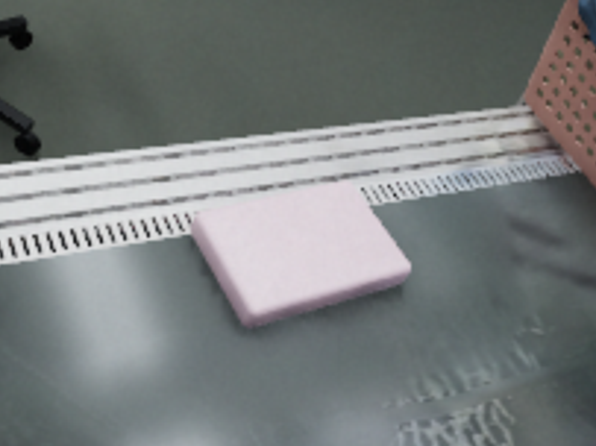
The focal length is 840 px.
So how far away from us is the pink block @ 321,239 in this picture? Report lengths in centimetres.
Maybe 82.7 centimetres.
Identify whichever of the surface at 571,379 and the surface at 24,362 lies farther from the camera.
The surface at 571,379 is the more distant one.
What's the straight distance from the surface at 24,362 over to the pink block @ 321,239? Report lengths in centimetres.
Somewhere around 31.0 centimetres.
What depth does the camera see the surface at 309,245 at? Report lengths in centimetres.
Looks like 81.7 centimetres.
Which one is more distant from the lens: the surface at 594,22 or the surface at 118,60?
The surface at 118,60 is the farther one.
Estimate depth: the surface at 27,45. Report lengths in centimetres.
203.0 centimetres.
